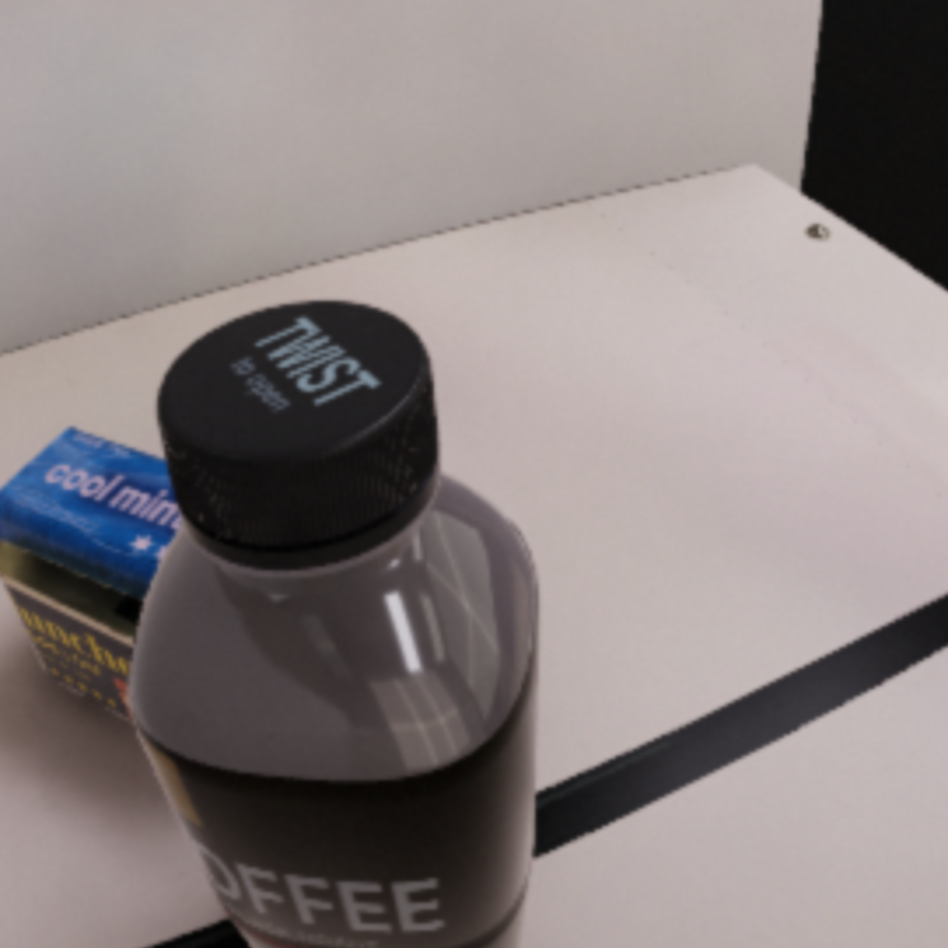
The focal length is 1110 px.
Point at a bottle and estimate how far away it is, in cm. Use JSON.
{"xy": [271, 764], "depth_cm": 15.6}
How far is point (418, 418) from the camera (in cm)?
14.5
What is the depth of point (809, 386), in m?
0.427
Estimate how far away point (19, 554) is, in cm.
29.4
